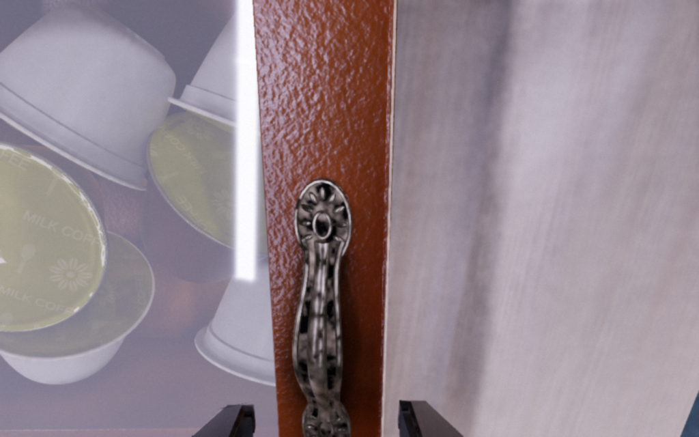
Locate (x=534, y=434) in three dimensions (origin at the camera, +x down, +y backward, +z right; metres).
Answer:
(0.092, -0.234, 0.079)

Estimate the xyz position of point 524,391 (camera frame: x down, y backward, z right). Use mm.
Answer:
(71, -226, 72)

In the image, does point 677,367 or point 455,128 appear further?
point 677,367

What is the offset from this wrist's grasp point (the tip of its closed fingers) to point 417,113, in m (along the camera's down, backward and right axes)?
(-0.068, -0.084, 0.025)

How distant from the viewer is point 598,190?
193 mm

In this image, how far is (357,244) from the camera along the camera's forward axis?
0.10 metres

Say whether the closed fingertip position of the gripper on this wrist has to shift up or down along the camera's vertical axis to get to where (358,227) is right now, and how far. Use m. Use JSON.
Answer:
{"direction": "up", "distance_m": 0.032}

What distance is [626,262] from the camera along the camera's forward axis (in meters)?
0.20

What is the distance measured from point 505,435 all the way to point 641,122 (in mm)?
138

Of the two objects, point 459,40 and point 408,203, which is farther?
point 408,203

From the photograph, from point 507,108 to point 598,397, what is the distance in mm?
131

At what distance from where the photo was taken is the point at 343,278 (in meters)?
0.10

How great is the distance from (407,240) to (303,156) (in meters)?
0.11

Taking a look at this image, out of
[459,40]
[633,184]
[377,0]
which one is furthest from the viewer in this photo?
[633,184]

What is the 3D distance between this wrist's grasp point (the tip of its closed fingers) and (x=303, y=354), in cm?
1.1

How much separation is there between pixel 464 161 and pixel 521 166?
20 millimetres

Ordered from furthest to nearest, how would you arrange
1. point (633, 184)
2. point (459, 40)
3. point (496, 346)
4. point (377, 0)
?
point (496, 346) > point (633, 184) > point (459, 40) > point (377, 0)

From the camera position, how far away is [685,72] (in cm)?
17.8

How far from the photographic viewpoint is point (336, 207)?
0.10 m

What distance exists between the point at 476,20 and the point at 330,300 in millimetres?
114

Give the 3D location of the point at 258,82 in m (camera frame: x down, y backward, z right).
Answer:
(-0.022, -0.090, -0.015)

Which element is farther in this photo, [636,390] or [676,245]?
[636,390]

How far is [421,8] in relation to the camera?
0.17 metres

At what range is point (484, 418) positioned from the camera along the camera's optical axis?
23.0cm

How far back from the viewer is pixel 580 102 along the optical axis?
0.18 m
